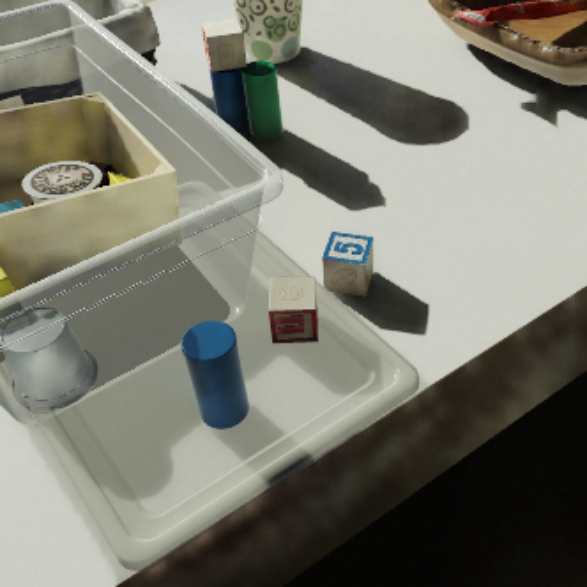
I need the width of the blue cylinder at (x=214, y=343).
(A) 1.3 cm (B) 2.8 cm (C) 13.0 cm (D) 6.1 cm
=> B
What's the z-distance of the cube at (x=216, y=36) from the camera?
(A) 57.8 cm (B) 121.0 cm
=> A
